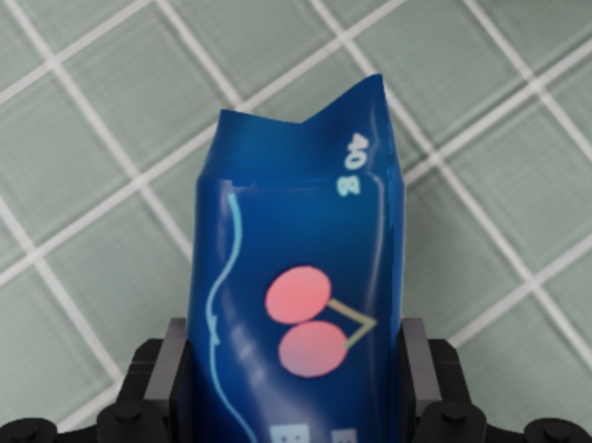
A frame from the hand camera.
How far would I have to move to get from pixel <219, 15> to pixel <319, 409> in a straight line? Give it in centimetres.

14.0 cm

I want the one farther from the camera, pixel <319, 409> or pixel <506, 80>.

Pixel <506, 80>

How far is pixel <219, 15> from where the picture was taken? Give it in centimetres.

27.3 cm

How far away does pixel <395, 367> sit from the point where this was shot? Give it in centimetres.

19.1 cm

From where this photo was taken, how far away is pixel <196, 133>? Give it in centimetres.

26.7 cm

